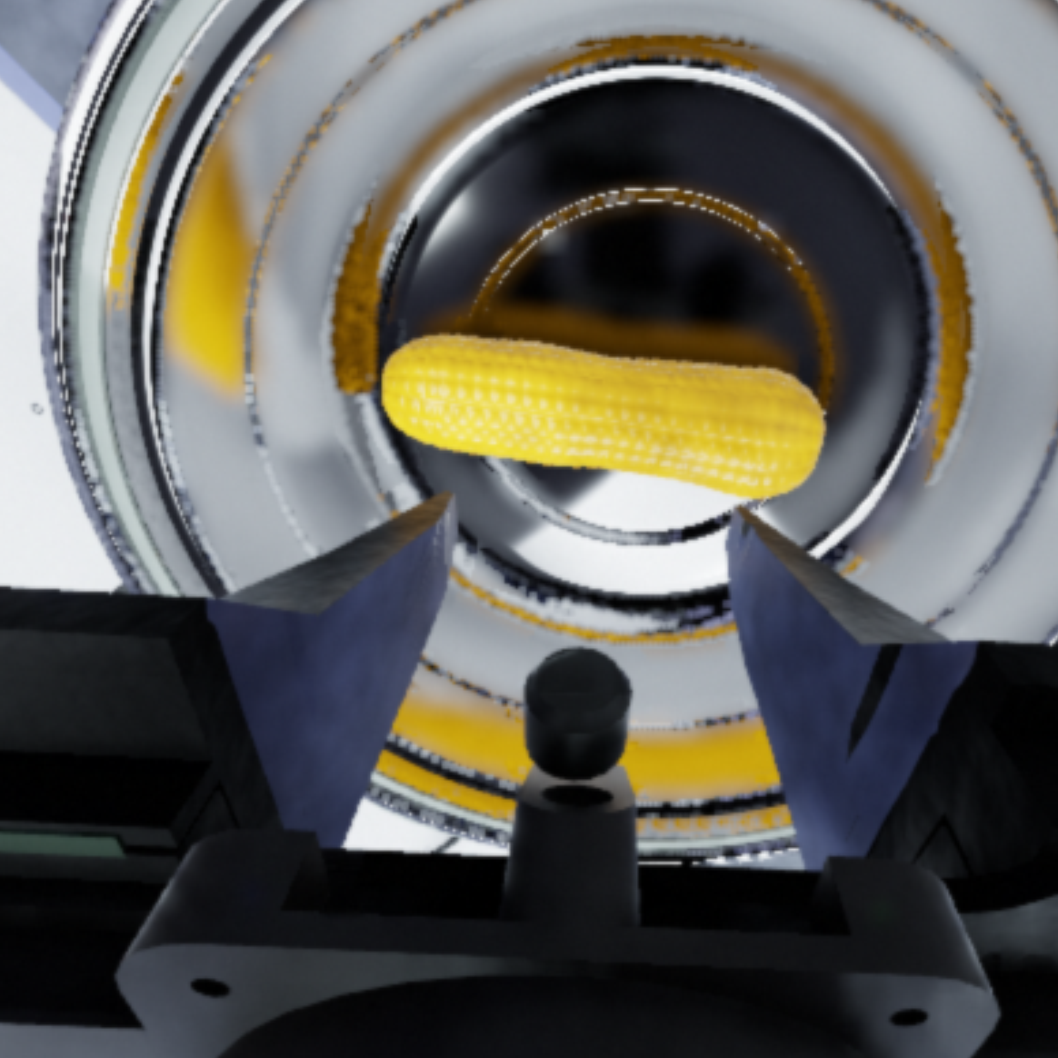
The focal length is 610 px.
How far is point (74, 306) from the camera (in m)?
0.108
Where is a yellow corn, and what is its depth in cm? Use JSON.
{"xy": [691, 404], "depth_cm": 17.1}
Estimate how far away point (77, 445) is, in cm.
11.9
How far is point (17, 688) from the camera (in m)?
0.061
